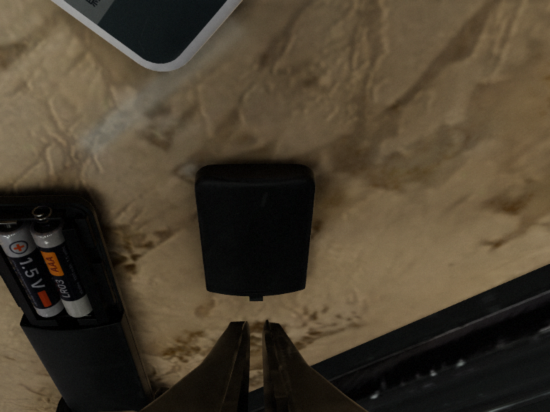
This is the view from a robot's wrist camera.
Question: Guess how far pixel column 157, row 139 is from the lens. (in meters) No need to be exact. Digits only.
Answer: 0.14

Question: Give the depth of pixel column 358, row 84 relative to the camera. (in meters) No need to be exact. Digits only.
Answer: 0.13

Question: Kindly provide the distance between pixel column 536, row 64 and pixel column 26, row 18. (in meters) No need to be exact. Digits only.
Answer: 0.13

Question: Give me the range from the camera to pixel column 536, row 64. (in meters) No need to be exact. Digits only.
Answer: 0.13

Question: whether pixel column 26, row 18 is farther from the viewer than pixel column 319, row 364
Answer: No

